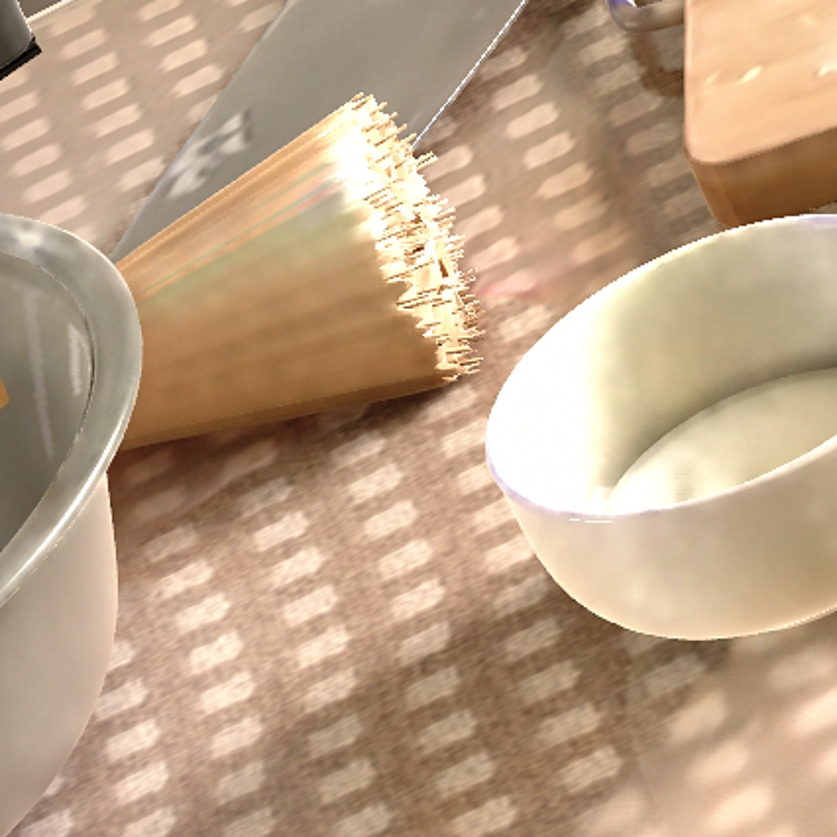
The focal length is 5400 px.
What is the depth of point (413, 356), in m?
1.307
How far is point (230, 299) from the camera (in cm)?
131.2
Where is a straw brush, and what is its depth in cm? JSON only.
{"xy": [295, 274], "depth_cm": 130.4}
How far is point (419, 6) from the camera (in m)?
1.472
